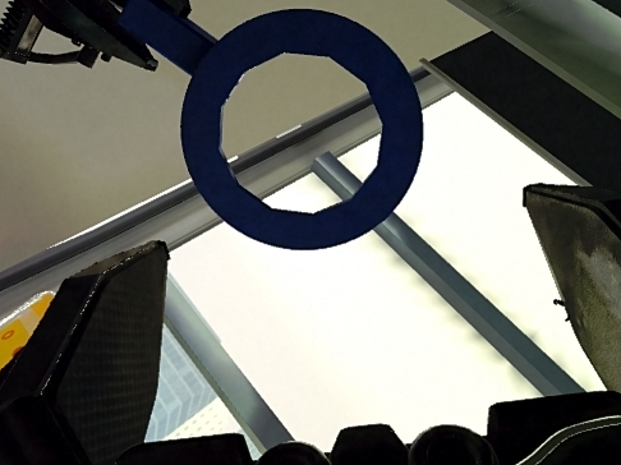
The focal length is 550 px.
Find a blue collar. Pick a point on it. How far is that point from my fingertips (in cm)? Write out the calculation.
Where the fingertips would meet: pixel (333, 233), depth ~ 11.7 cm
Blue collar: pixel (206, 152), depth ~ 16.2 cm
Ahead = object depth - fingertip depth = 16.2 - 11.7 = 4.5 cm
Right of the fingertips ~ -3.3 cm
Down from the fingertips ~ -2.1 cm
Straight-line distance = sqrt(ahead**2 + right**2 + down**2) = sqrt(4.5**2 + (-3.3)**2 + (-2.1)**2) = 6.0 cm
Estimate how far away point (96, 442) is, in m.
0.076
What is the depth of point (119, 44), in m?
0.166
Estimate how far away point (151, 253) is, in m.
0.109
